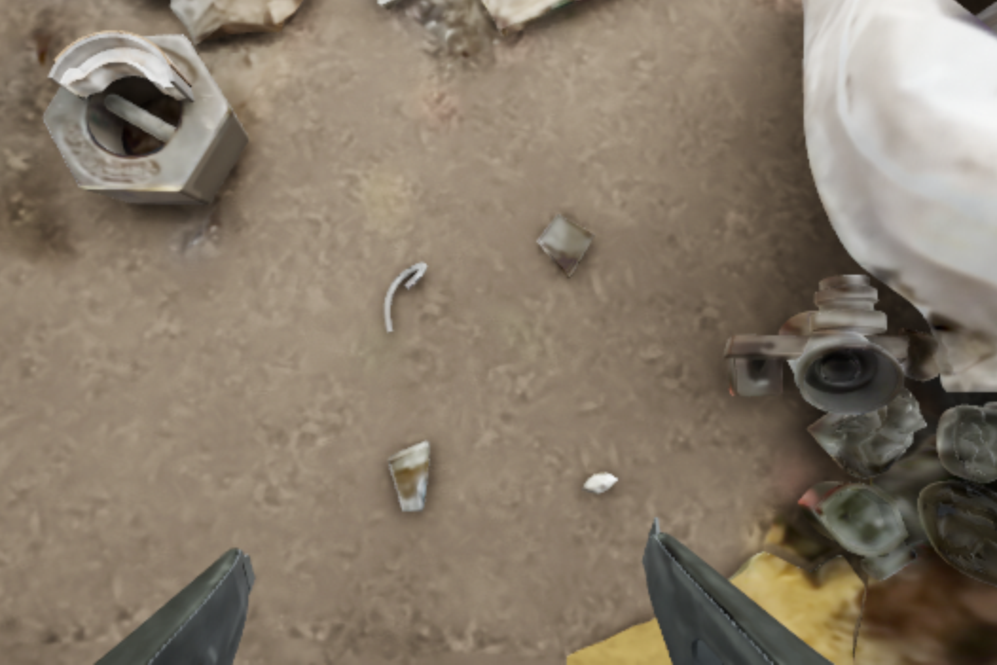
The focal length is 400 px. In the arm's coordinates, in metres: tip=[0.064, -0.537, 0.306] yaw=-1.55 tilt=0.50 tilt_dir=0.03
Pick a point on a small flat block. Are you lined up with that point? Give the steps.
Small flat block: at (561, 249)
Where the gripper would land: (451, 408)
Error right in the picture ≈ 0.111 m
Error up in the picture ≈ 0.159 m
Picture right, in the arm's axes = (cos(yaw), sin(yaw)) = (cos(-1.55), sin(-1.55)) = (0.021, -1.000)
Picture up, in the arm's axes = (-sin(yaw), cos(yaw)) = (1.000, 0.021)
Move = error right × picture right + error up × picture up = 0.111 × (0.021, -1.000) + 0.159 × (1.000, 0.021) = (0.161, -0.108) m
New position = tip + move = (0.064, -0.537) + (0.161, -0.108) = (0.225, -0.645) m
Length of the move = √(0.161² + (-0.108)²) = 0.194 m
Lined up (within 0.02 m)? 0.194 ≥ 0.02, so no
